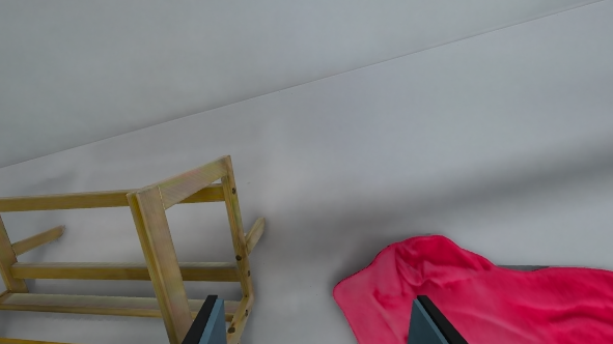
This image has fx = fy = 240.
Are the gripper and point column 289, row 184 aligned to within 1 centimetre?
No
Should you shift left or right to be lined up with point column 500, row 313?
Right
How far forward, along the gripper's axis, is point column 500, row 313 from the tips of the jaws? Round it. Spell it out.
Thirteen centimetres
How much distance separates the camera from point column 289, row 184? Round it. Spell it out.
Forty-two centimetres
